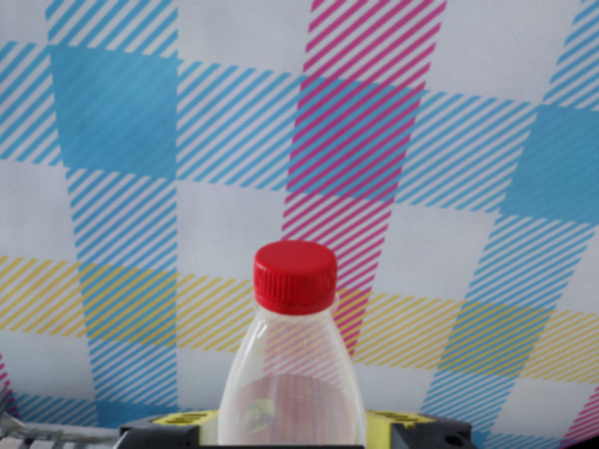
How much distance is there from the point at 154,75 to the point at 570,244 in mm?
363

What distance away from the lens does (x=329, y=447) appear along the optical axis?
0.341ft

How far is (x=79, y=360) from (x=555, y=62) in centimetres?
48.2

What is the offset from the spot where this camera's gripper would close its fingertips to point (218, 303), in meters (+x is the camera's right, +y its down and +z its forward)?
(-0.070, -0.021, 0.168)

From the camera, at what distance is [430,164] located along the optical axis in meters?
0.30

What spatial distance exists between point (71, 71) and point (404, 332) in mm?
355

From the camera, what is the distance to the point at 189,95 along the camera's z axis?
0.889ft

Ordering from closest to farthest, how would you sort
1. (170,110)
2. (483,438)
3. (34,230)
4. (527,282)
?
(170,110)
(34,230)
(527,282)
(483,438)

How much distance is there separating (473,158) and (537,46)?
0.272 ft

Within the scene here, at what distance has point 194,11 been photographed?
249 mm

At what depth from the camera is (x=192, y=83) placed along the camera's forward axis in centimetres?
26.7

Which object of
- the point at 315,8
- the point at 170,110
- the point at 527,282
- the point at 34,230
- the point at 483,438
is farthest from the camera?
the point at 483,438

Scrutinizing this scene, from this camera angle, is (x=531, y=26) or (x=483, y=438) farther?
(x=483, y=438)

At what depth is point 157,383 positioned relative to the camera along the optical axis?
1.283 ft

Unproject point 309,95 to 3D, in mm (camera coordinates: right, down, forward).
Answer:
(7, -93, 276)

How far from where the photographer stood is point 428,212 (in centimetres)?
32.1

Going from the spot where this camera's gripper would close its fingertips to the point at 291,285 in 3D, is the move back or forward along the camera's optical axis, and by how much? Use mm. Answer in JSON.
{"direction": "back", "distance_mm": 59}

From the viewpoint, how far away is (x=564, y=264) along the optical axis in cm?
35.0

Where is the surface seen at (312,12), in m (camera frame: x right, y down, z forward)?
(0.008, -0.140, 0.254)

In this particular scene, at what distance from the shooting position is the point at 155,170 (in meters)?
0.29

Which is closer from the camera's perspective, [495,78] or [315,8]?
[315,8]

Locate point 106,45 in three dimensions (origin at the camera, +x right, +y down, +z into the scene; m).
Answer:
(-0.132, -0.123, 0.254)

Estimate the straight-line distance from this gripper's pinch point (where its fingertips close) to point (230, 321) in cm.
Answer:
18.8

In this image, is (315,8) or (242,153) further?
(242,153)

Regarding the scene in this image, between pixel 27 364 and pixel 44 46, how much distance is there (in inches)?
12.15

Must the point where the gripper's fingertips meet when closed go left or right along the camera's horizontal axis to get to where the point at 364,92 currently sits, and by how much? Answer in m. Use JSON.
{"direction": "right", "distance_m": 0.051}

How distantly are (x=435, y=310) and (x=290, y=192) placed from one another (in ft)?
0.59
